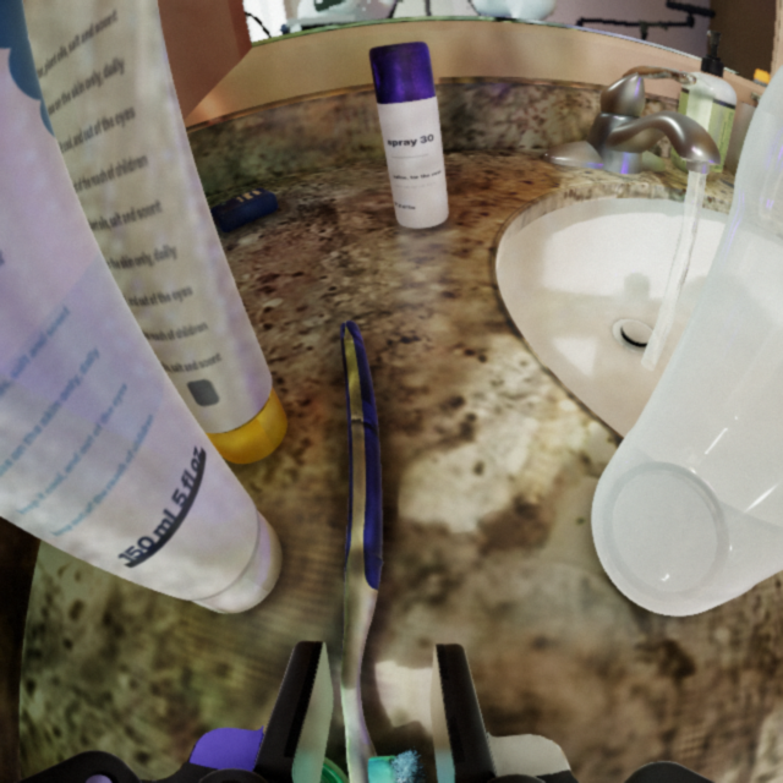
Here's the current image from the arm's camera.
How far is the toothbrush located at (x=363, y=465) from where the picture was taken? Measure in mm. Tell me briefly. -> Somewhere near 122 mm.
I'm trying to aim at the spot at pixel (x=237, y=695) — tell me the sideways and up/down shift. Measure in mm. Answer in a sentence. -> Adjust 42 mm left and 24 mm down.
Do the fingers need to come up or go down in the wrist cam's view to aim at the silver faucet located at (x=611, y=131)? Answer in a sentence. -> Nudge it up.
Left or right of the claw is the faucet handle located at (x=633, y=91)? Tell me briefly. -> Right!
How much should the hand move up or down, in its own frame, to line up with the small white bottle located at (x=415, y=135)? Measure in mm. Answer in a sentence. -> The small white bottle located at (x=415, y=135) is 202 mm up.
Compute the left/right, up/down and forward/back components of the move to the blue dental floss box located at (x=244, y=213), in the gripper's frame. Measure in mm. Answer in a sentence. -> The hand-frame displacement from the fingertips to the blue dental floss box located at (x=244, y=213) is 112 mm left, 190 mm up and 212 mm forward.
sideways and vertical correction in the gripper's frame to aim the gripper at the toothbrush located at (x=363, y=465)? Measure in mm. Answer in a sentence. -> In the gripper's frame, pointing the fingers straight at the toothbrush located at (x=363, y=465) calls for a shift of 6 mm left and 38 mm up.
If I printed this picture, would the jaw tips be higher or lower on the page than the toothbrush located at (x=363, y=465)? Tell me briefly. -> The jaw tips are lower in the picture.
